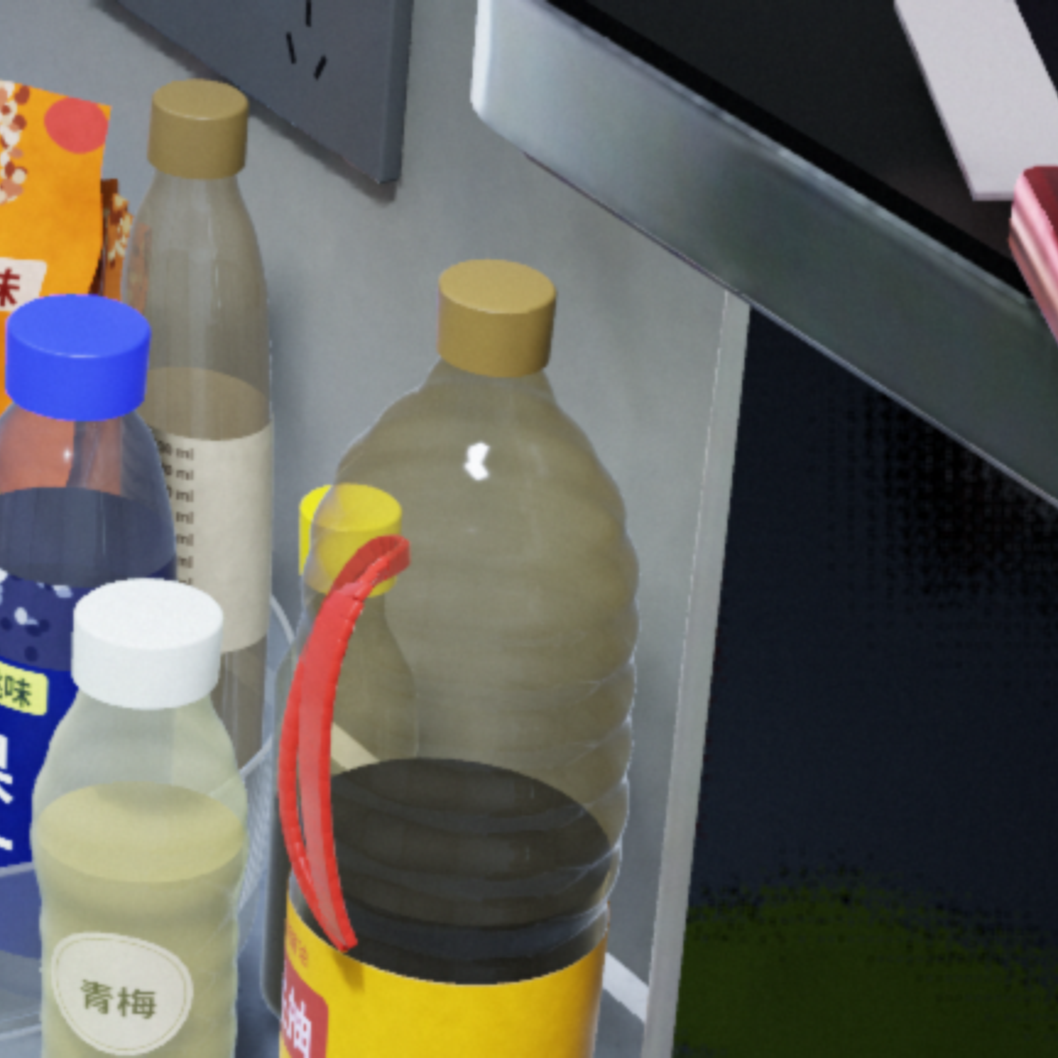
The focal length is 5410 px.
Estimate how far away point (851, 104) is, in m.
1.060
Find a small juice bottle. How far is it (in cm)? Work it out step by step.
Position in the image: (128, 868)
Edge pixels: (37, 873), (244, 873)
Span in the image = 244 − 37 = 207 px
Physical span ≈ 5.6 cm
Depth = focal length × physical span / span in the image = 5410 × 5.6 / 207 = 146.4 cm
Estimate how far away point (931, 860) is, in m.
1.241
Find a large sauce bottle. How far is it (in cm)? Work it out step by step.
Position in the image: (459, 934)
Edge pixels: (287, 704), (631, 720)
Span in the image = √((631 − 287)² + (720 − 704)²) = 344 px
Physical span ≈ 8.9 cm
Depth = focal length × physical span / span in the image = 5410 × 8.9 / 344 = 140.0 cm
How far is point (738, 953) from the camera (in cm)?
131.9
